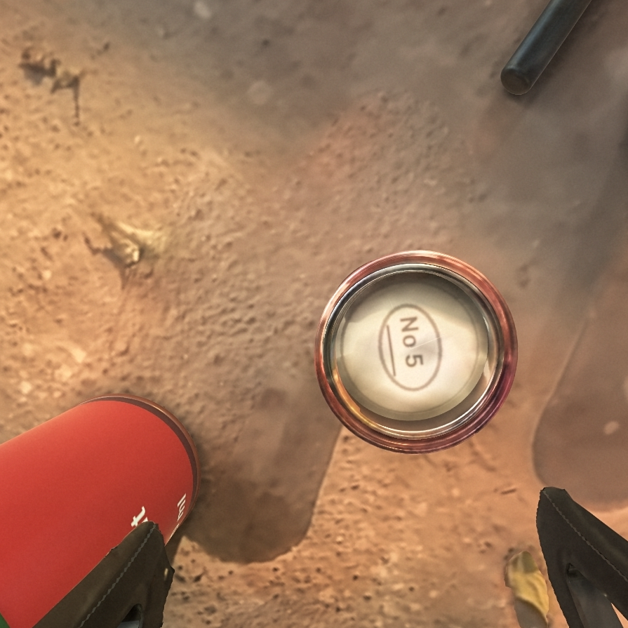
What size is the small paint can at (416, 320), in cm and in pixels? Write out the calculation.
True size ≈ 8.2 cm
Endpoints: (416, 249), (416, 454)
Apparent size = 454 - 249 = 205 px
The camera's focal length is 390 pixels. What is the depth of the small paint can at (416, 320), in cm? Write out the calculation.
Depth = focal length · true size / apparent size = 390 · 8.2 / 205 = 15.6 cm
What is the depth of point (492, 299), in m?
0.155
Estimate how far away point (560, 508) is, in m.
0.083
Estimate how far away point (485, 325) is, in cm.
15.9
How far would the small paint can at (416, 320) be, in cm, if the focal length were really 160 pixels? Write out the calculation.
Depth = focal length · true size / apparent size = 160 · 8.2 / 205 = 6.4 cm
